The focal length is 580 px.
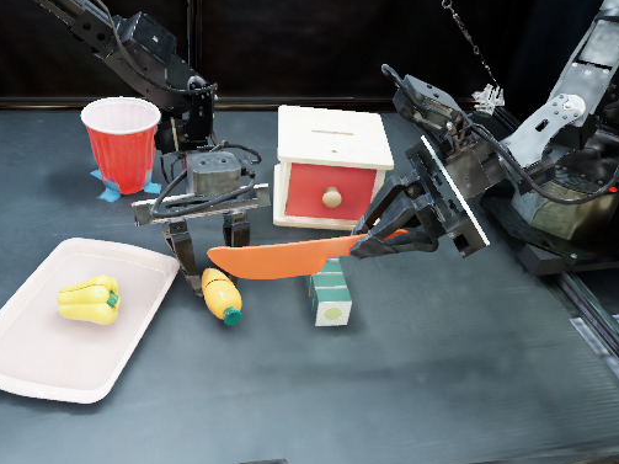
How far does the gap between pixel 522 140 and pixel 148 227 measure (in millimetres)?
480

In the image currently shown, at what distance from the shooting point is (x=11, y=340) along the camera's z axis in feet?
1.918

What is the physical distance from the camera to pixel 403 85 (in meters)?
0.458

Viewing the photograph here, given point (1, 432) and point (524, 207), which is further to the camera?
point (524, 207)

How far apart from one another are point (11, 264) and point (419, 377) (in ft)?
1.583

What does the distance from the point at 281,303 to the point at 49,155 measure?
0.454 metres

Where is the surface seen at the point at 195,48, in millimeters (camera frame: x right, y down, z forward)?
(-193, -310, 977)

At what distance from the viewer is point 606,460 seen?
572 mm

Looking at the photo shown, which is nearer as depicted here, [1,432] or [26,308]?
[1,432]

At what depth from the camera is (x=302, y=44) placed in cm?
103.4

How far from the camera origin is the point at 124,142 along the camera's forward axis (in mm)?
745

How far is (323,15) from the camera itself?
1011 mm

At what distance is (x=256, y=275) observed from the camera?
57.1 centimetres

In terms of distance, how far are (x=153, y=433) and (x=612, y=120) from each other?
63.4 centimetres

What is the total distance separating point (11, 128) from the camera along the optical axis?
92.2cm

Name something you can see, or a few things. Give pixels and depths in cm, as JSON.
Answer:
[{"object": "green block", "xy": [331, 282], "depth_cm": 65.5}, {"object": "yellow pepper", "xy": [92, 308], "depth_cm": 58.4}, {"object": "red plastic party cup", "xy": [113, 127], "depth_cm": 81.7}]

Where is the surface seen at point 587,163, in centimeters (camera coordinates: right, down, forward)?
(35.9, -8.9, 74.5)

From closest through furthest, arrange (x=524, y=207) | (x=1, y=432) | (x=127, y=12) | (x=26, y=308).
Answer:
(x=1, y=432) < (x=26, y=308) < (x=524, y=207) < (x=127, y=12)
